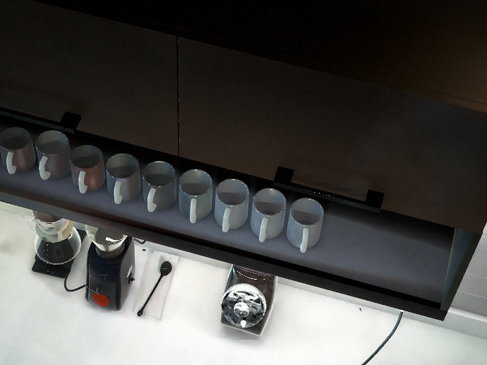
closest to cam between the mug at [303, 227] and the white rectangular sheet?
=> Pretty sure it's the mug.
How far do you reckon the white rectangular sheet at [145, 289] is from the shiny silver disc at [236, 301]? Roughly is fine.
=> Approximately 0.3 metres.
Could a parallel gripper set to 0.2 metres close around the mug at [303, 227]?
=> Yep.
